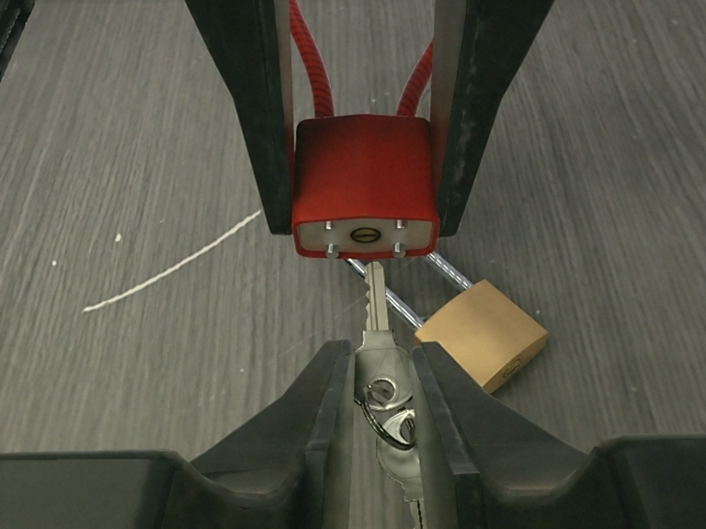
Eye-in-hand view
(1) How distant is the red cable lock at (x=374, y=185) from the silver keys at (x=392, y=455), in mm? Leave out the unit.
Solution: 59
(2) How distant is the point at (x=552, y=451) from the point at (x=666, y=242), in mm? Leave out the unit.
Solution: 173
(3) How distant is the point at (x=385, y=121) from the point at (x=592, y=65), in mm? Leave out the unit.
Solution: 156
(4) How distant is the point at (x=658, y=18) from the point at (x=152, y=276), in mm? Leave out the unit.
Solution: 236
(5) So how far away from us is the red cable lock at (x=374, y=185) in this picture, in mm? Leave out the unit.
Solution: 159
